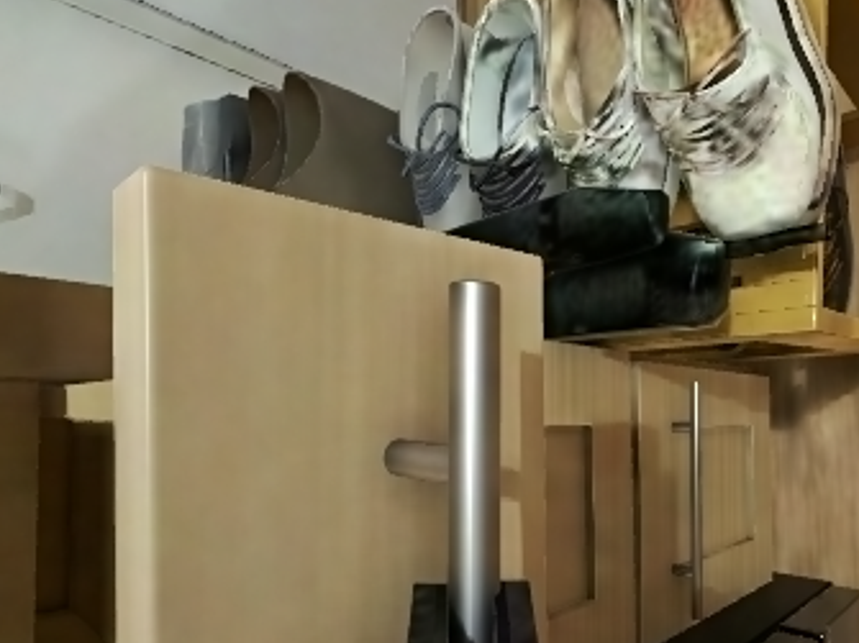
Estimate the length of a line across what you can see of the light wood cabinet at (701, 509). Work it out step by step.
Actual span ≈ 22.5 cm
Edge pixels: (701, 369), (701, 619)
Span in pixels = 619 − 369 = 250 px
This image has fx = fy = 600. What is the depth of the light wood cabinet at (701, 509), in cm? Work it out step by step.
Depth = focal length × actual span ÷ span in pixels = 600 × 22.5 ÷ 250 = 54.0 cm
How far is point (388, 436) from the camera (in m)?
0.140
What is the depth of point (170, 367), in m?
0.106
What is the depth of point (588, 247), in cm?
38.6
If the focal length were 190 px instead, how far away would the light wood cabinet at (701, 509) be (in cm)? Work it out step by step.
Depth = focal length × actual span ÷ span in pixels = 190 × 22.5 ÷ 250 = 17.1 cm
